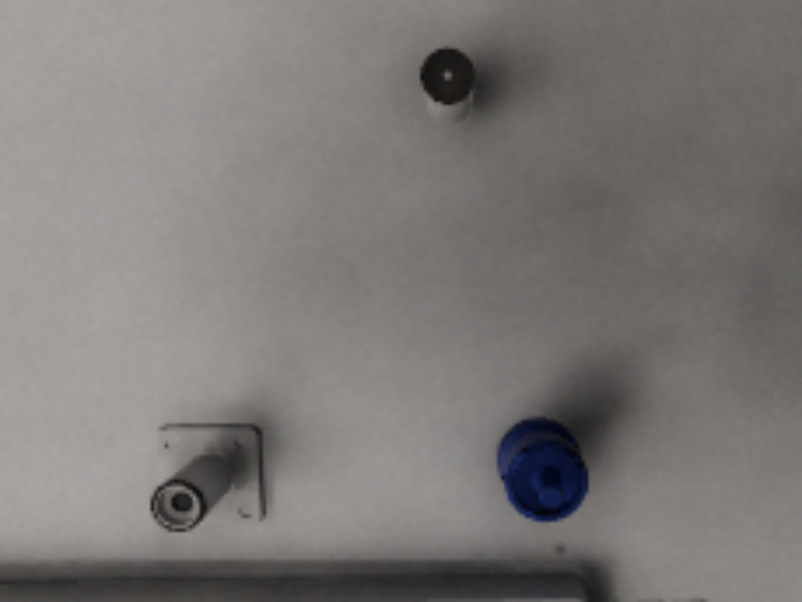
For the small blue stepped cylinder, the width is 1.3 centimeters.
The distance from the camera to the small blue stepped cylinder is 11.9 centimeters.
